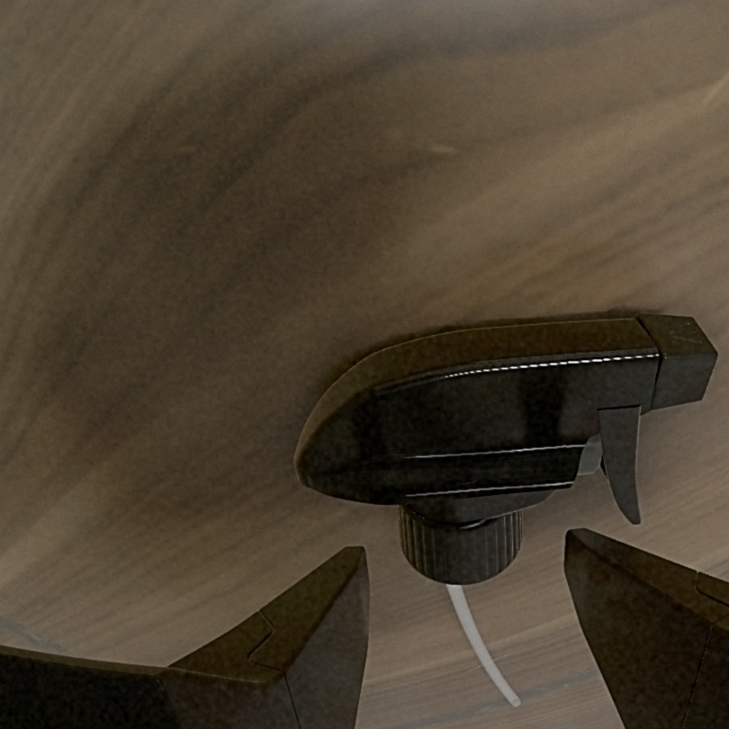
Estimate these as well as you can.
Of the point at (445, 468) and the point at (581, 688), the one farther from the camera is the point at (581, 688).
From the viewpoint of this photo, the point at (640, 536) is 16.0 cm away.
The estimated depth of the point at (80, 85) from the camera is 8.2 cm.
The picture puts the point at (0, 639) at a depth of 23.1 cm.
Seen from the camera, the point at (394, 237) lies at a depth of 10.2 cm.
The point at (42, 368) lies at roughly 12.0 cm from the camera.
